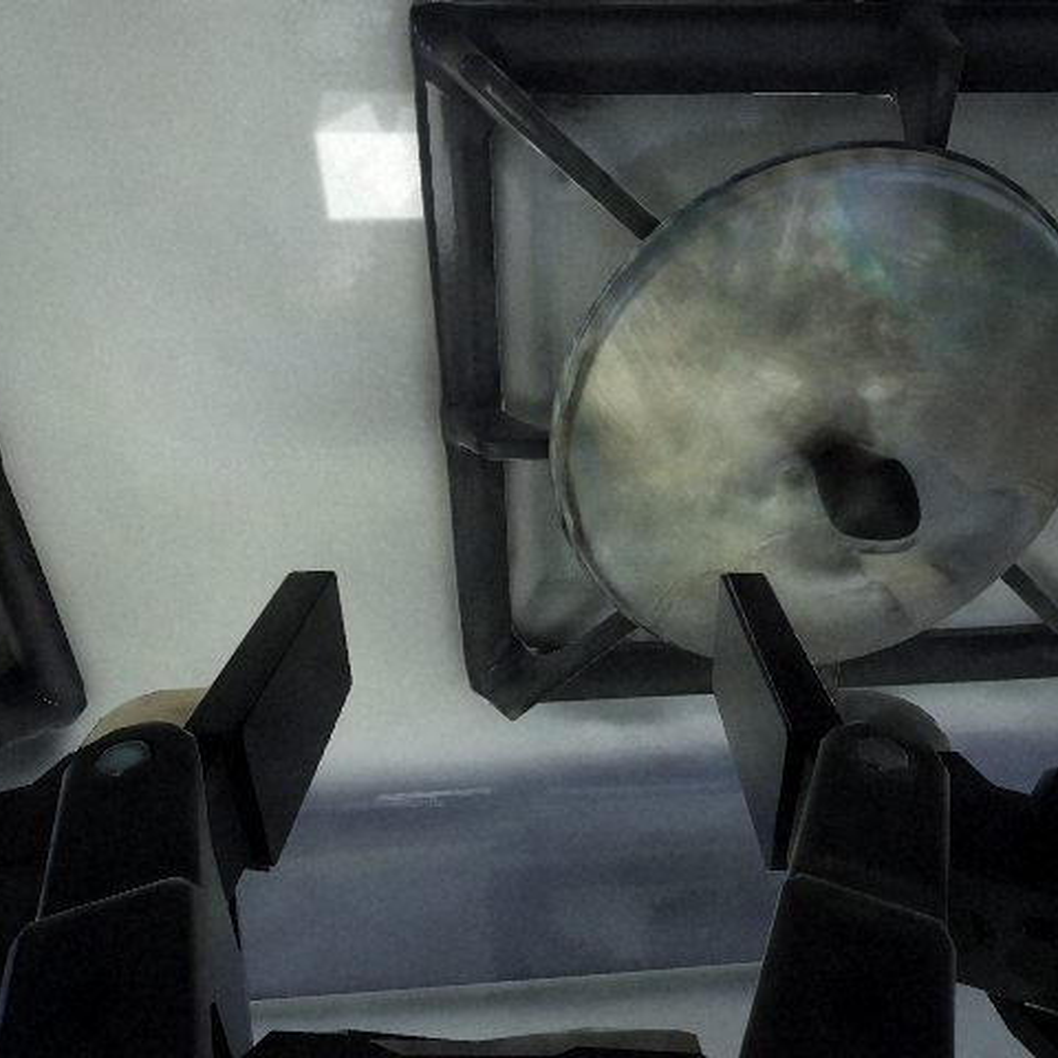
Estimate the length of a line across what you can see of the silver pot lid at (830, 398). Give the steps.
Actual size ≈ 15.4 cm
Endpoints: (619, 610), (1033, 196)
Apparent size = sqrt((1033 - 619)^2 + (610 - 196)^2) = 585 px
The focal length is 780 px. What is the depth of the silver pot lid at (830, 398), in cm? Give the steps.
Depth = focal length * actual size / apparent size = 780 * 15.4 / 585 = 20.5 cm
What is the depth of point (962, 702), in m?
0.328
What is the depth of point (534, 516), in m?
0.300
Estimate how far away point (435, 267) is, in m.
0.225
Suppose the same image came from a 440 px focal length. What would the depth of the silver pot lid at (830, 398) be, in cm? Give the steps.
Depth = focal length * actual size / apparent size = 440 * 15.4 / 585 = 11.6 cm
